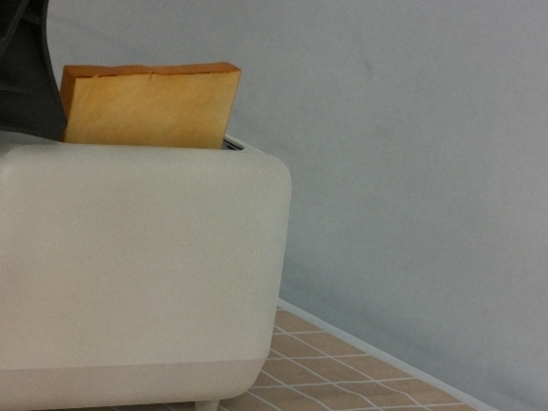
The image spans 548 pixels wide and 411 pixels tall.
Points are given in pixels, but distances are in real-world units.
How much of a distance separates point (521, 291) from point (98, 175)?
14.58 inches

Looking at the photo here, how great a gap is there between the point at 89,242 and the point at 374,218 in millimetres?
394

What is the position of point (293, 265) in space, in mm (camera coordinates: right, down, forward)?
(14, 45, 1614)

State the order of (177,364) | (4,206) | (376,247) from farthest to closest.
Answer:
(376,247), (177,364), (4,206)

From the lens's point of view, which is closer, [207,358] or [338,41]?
[207,358]

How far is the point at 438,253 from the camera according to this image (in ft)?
4.922

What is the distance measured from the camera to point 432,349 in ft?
4.932

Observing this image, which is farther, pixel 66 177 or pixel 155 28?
pixel 155 28

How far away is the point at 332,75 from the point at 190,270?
14.68 inches

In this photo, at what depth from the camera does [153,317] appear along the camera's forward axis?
1.238 metres

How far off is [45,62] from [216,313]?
8.47 inches

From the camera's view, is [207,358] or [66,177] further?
[207,358]

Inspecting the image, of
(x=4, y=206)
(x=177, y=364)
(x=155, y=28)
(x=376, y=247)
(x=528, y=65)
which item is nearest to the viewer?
(x=4, y=206)

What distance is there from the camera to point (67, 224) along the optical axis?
118.3 centimetres

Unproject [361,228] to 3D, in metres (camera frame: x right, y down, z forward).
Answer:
(0.063, 0.017, 1.558)

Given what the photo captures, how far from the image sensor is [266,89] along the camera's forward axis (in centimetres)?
163.9

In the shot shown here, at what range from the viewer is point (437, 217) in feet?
4.925

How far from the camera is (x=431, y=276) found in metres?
1.505

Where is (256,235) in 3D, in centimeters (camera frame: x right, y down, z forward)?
(-1.0, 1.8, 127.2)

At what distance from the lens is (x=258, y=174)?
126.3cm

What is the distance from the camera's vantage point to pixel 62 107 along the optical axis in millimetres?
1154

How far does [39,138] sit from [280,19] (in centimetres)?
47.2

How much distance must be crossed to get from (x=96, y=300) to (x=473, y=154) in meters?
0.366
